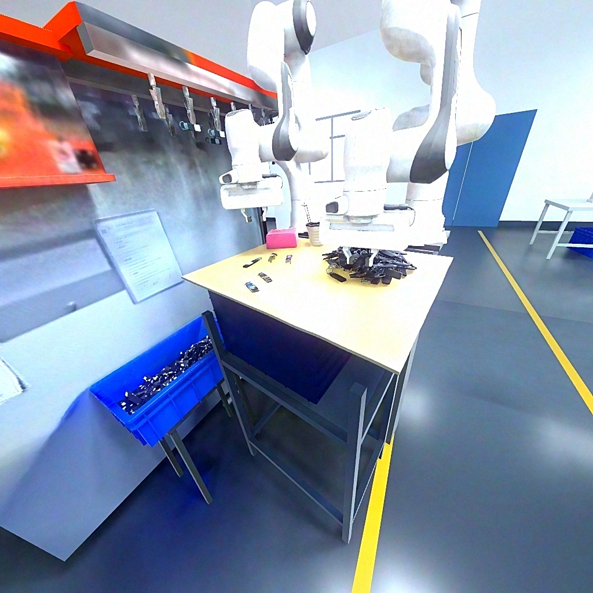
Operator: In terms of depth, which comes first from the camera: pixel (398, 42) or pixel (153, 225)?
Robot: Pixel (398, 42).
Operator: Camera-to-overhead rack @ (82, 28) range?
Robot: 451mm.
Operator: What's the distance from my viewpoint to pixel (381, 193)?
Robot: 440mm.
